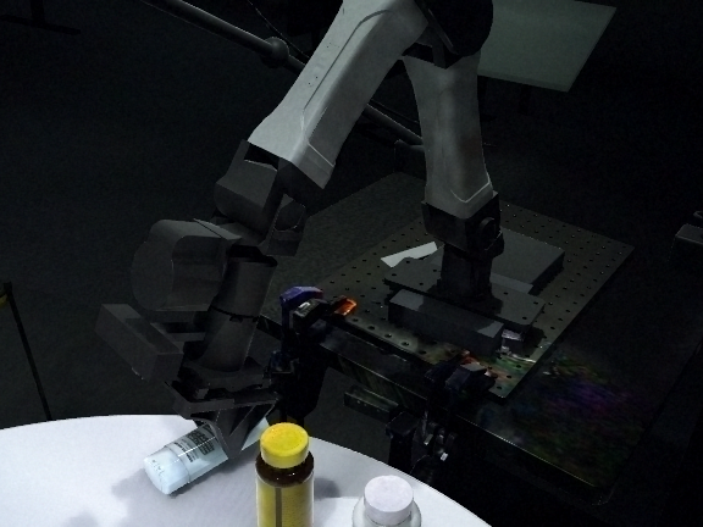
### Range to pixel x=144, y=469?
Looks like 767 mm.

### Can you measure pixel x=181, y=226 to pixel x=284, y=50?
Roughly 639 mm.

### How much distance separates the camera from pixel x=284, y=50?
About 1204 mm.

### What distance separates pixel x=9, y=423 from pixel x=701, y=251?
Roughly 1935 mm.

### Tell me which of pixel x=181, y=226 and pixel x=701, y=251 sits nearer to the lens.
That would be pixel x=181, y=226.

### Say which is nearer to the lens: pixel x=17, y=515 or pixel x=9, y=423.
I'd say pixel x=17, y=515.

